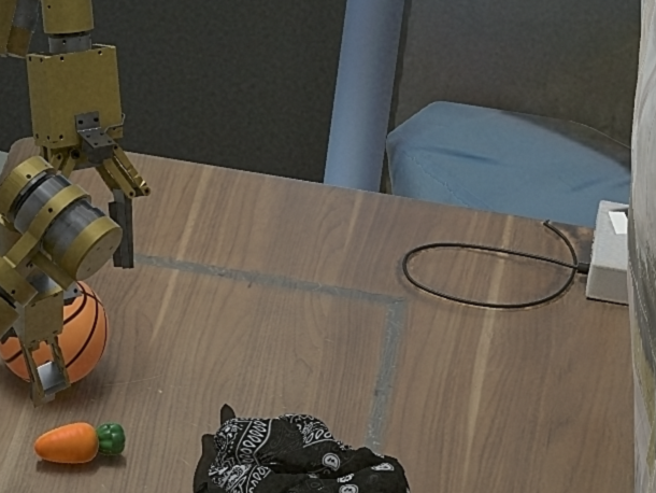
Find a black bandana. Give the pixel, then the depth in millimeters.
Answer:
(279, 474), 4362 millimeters

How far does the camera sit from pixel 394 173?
6.147 meters

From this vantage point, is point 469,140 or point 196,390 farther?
point 469,140

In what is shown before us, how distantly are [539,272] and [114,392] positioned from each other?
55.0 cm

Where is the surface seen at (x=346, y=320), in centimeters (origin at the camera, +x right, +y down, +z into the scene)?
(2.0, 7.9, 471.7)

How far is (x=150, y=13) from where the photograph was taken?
243.68 inches

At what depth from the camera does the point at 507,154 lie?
6.125 meters

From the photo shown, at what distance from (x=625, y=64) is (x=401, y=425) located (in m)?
1.734

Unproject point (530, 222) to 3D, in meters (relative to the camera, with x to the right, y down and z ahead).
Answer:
(0.227, -0.027, 4.930)

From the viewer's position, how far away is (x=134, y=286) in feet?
15.513

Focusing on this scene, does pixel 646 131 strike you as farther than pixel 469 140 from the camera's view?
No

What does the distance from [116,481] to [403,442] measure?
313 millimetres

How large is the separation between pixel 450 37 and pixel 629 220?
74.32 inches

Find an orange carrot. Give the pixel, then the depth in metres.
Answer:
[54,445], 4.407 metres

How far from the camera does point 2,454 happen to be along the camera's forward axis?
4436mm

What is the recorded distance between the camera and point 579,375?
184.05 inches

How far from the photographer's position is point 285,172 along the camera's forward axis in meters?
6.275

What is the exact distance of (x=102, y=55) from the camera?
446.1 cm

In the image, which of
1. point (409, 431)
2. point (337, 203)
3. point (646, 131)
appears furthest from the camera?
point (337, 203)
